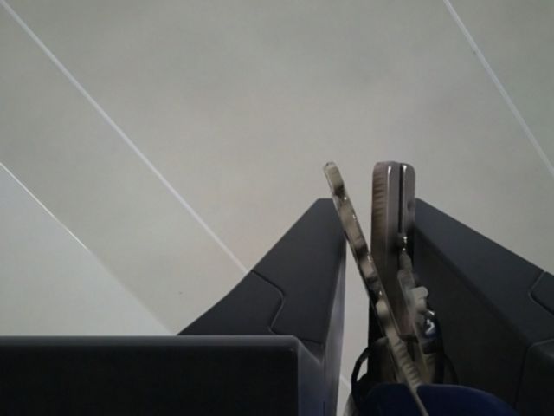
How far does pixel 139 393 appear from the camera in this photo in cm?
3.7

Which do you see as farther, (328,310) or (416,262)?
(416,262)

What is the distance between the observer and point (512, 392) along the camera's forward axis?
6.3cm

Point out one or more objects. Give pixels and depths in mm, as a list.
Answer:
- keys (402,318): 84 mm

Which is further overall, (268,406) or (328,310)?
(328,310)

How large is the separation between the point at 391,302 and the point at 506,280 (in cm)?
1.7

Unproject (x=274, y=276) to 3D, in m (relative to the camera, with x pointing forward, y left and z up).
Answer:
(0.075, 0.000, -0.008)

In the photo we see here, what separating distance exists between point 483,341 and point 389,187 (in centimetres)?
2.4

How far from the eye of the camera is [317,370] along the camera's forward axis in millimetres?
51

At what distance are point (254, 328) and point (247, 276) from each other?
0.043 feet

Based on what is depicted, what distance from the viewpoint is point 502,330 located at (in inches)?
2.51

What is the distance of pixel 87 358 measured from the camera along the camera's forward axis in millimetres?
36

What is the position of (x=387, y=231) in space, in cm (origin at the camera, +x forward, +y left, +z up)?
(8.4, -1.5, -0.3)

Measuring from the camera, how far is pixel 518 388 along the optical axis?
2.41 inches

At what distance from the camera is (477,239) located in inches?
3.38

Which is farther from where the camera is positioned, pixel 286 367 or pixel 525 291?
pixel 525 291

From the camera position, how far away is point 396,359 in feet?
0.24
